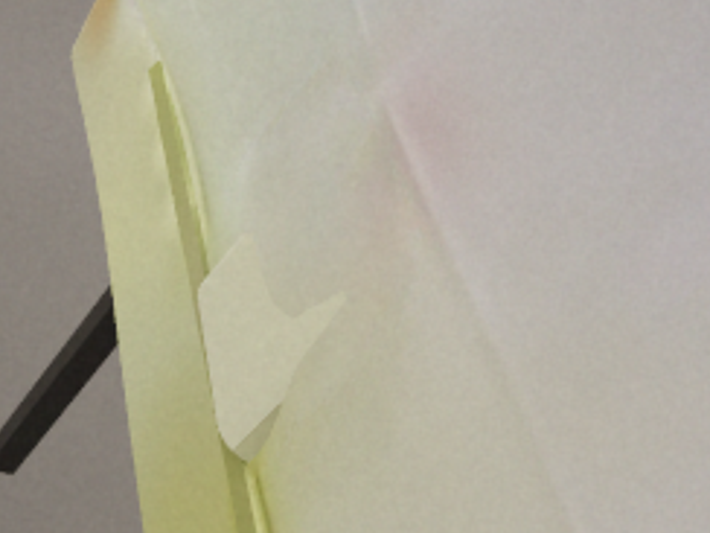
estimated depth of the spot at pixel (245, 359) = 672 mm.
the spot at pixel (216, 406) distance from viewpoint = 688 mm.
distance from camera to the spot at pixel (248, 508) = 670 mm.
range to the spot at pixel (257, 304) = 673 mm.
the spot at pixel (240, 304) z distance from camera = 690 mm.
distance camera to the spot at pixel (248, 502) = 671 mm.
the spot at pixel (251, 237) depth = 694 mm.
